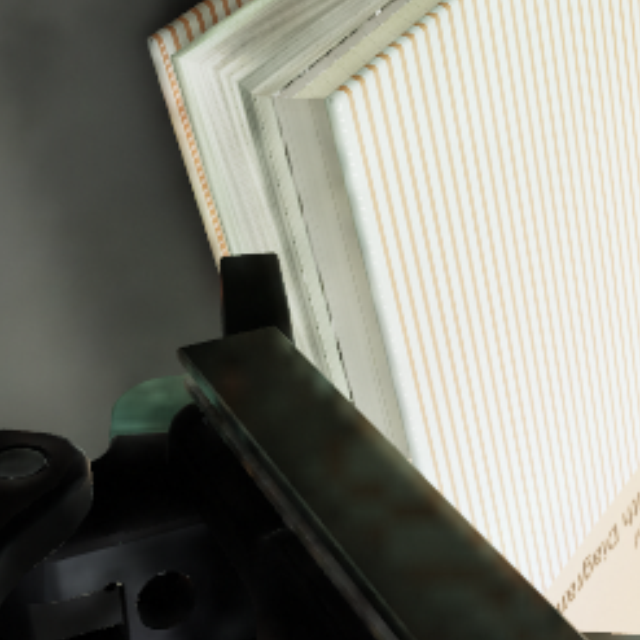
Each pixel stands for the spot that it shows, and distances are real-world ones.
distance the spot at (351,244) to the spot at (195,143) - 3.5 centimetres
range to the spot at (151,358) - 22.2 centimetres
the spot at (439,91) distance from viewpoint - 19.0 centimetres
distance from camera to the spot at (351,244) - 19.4 centimetres
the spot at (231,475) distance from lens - 11.2 centimetres
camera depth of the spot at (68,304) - 20.4 centimetres
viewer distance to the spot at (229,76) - 19.3 centimetres
